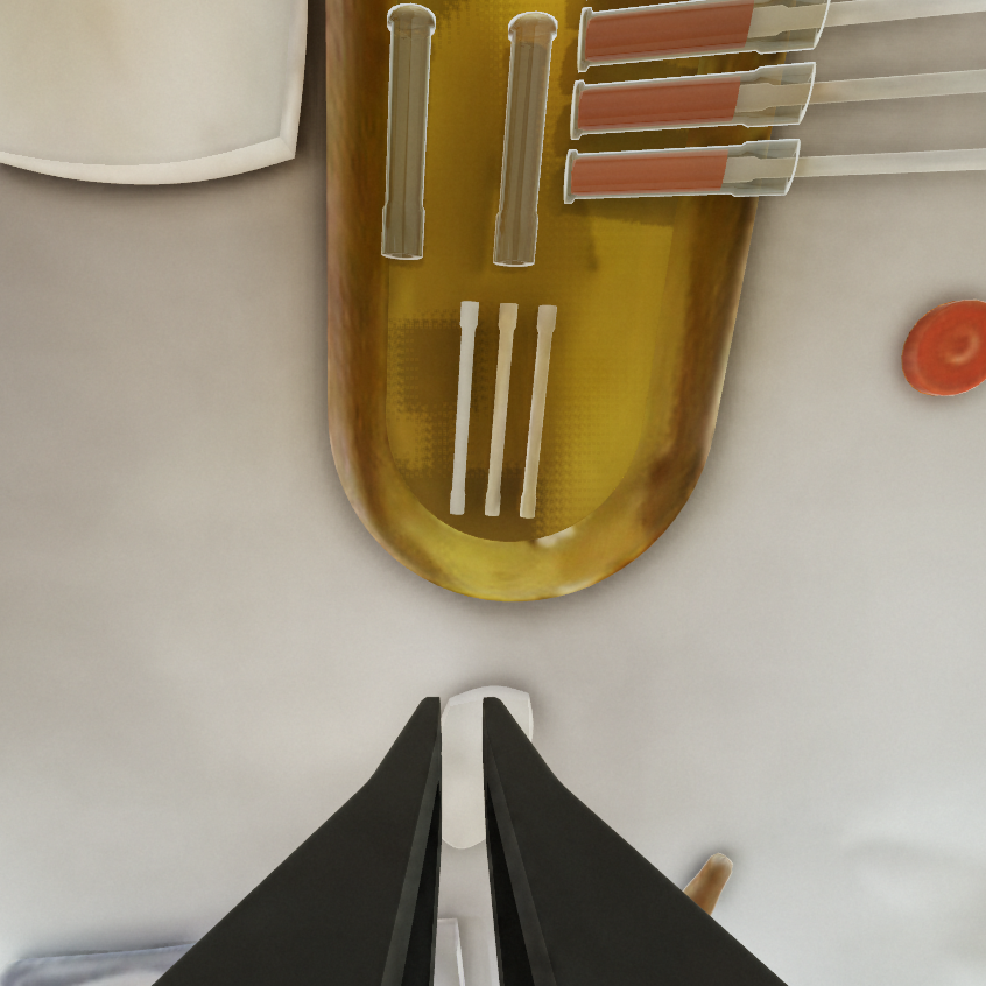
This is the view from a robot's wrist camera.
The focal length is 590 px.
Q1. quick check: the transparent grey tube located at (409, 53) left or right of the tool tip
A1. left

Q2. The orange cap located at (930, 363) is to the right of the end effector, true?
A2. yep

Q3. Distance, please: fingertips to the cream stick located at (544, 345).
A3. ~8.7 cm

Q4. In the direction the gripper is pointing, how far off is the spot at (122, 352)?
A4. ~6.4 cm

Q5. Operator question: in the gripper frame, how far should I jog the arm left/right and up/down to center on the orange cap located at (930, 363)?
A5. 11.0 cm right; 5.7 cm up

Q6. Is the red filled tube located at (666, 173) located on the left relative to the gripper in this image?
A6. nope

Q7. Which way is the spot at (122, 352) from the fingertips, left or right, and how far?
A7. 8.4 cm left

